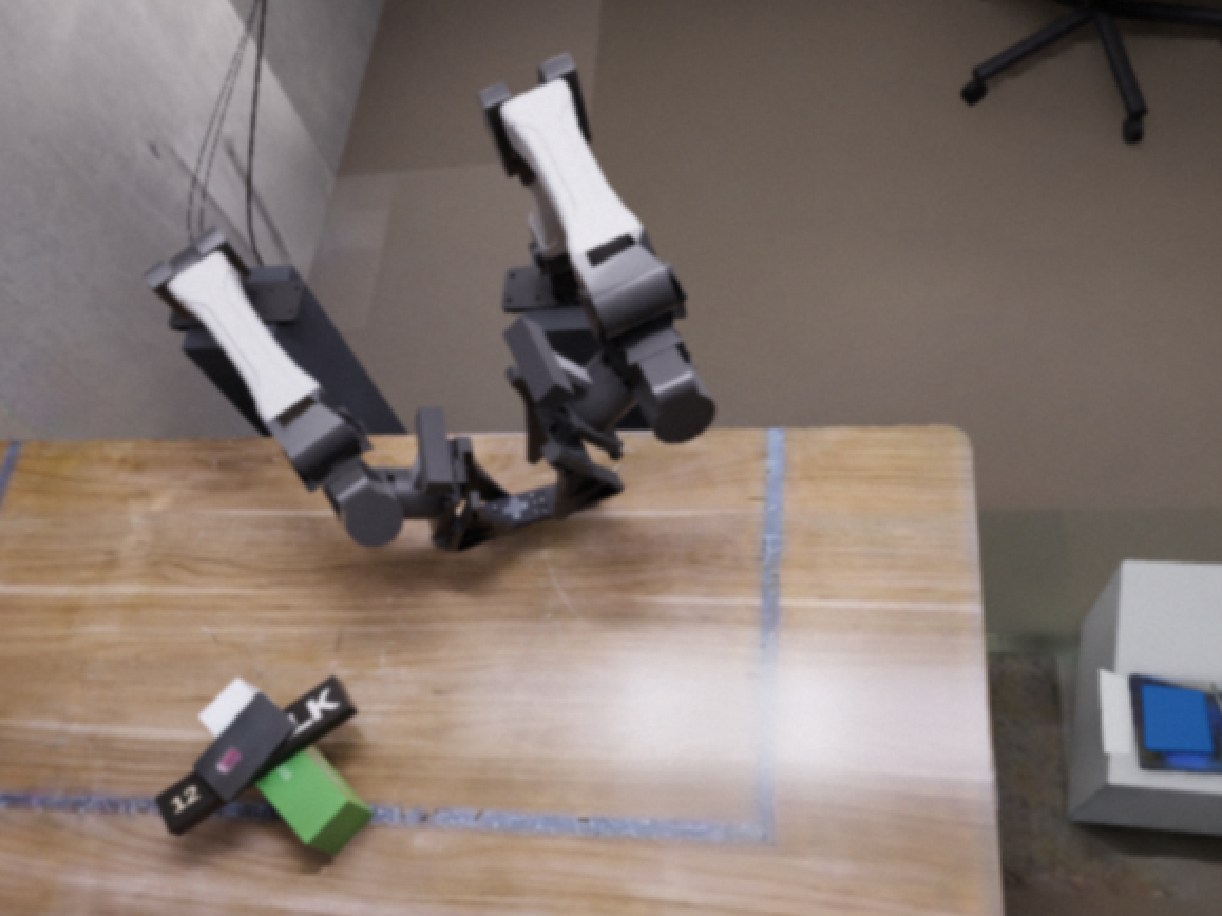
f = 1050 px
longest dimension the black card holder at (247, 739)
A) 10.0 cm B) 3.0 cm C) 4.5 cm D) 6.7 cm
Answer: A)
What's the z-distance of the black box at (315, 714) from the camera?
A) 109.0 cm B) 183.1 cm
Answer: A)
